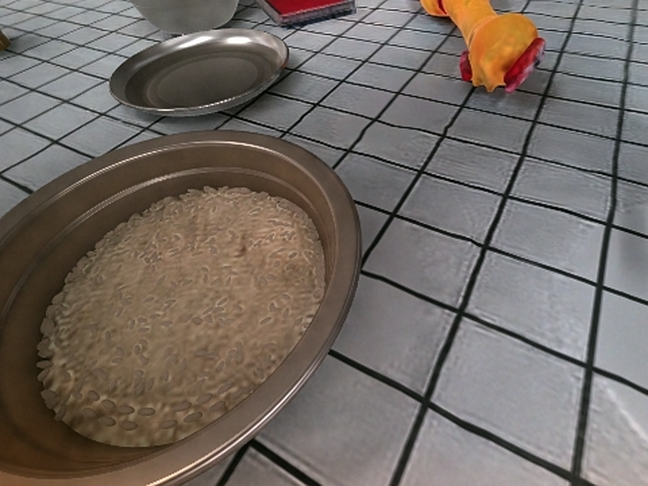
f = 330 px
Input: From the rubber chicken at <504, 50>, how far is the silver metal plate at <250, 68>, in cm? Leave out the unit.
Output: 20.1
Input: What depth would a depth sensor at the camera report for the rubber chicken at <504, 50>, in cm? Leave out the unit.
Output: 20.0
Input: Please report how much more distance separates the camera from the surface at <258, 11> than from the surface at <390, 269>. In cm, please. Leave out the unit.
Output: 23.2
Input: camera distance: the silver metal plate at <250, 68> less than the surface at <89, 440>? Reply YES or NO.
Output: NO
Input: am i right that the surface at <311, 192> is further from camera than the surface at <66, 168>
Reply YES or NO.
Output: NO
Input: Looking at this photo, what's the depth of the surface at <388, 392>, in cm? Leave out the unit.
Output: 11.8
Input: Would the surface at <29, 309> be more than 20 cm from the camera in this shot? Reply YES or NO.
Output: NO
